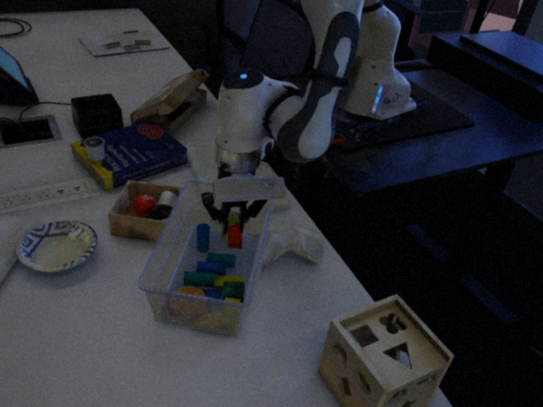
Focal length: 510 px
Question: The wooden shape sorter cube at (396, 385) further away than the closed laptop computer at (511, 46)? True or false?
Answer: false

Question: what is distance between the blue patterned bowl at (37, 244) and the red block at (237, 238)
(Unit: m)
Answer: approx. 0.42 meters

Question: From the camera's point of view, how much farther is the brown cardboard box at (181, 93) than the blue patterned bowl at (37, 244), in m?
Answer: approx. 0.42 meters

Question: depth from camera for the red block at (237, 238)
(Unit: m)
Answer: approx. 1.08 meters

